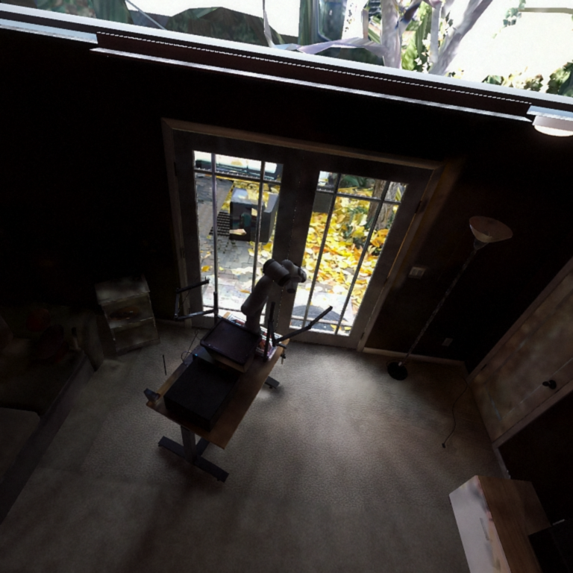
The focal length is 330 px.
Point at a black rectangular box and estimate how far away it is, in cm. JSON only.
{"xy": [208, 387], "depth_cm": 209.4}
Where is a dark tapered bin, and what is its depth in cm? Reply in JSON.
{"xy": [222, 334], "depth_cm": 232.3}
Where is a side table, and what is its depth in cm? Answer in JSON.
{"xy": [130, 333], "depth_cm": 328.0}
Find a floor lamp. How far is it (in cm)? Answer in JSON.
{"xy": [498, 231], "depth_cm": 228.7}
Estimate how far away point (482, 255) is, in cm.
267.5
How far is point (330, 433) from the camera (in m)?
2.856
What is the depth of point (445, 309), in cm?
309.0
